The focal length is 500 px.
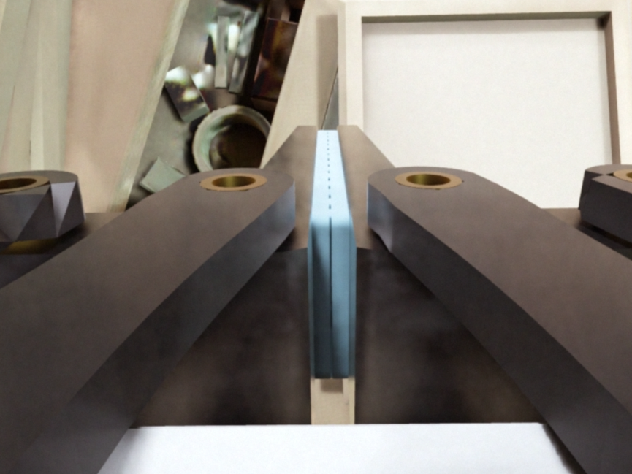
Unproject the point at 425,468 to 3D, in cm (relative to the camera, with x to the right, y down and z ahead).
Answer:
(0.5, 1.0, 2.2)

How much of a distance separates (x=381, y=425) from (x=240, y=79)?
1.013ft

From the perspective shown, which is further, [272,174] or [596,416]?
[272,174]

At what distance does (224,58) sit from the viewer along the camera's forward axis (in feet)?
1.020

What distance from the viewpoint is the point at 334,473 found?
22mm

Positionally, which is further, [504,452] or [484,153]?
[484,153]

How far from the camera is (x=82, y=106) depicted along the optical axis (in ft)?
0.759

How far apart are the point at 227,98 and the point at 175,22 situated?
0.076m

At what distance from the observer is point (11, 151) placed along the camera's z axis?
18.8cm

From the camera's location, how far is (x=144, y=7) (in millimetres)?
233

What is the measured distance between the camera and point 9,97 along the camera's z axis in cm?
18.3

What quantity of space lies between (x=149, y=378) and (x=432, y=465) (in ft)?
0.044

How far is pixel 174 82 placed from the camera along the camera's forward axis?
0.303 metres

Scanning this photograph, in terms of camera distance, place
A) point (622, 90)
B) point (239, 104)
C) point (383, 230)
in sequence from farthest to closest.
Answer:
point (239, 104) > point (622, 90) > point (383, 230)

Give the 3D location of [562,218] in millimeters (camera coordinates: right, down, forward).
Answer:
(24, -2, 49)

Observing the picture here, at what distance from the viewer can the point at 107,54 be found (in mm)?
232

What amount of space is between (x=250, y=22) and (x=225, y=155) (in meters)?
0.085
